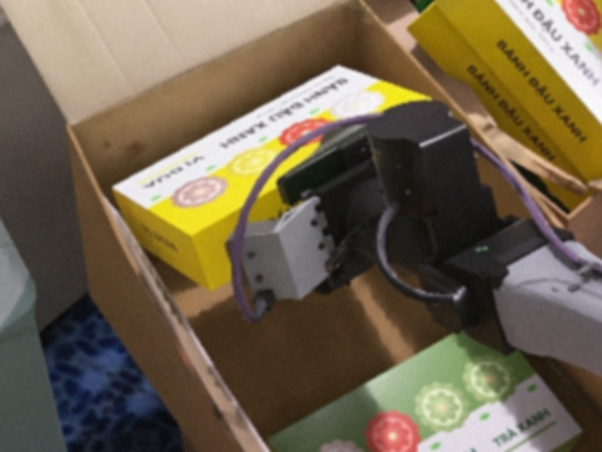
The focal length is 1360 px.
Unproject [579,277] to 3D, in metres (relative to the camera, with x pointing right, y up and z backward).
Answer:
(0.163, -0.030, -0.794)

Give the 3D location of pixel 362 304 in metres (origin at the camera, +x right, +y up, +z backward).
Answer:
(0.057, -0.073, -1.267)

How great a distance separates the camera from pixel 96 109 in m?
1.10

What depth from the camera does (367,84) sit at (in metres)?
1.15

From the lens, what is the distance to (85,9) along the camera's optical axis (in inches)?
44.48

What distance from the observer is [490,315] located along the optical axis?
0.84m

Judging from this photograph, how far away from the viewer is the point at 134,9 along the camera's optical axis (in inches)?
44.86

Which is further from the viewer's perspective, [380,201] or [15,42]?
[15,42]

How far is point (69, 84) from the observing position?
43.47 inches

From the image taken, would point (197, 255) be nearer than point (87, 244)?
Yes

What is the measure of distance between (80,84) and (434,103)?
0.34m

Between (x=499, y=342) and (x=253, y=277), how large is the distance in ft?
0.67

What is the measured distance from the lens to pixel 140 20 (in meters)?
1.14

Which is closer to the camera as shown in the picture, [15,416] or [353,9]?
[353,9]

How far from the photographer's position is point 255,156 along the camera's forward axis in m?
1.09

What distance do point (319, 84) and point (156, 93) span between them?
0.473ft

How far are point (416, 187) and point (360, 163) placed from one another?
4.65 inches
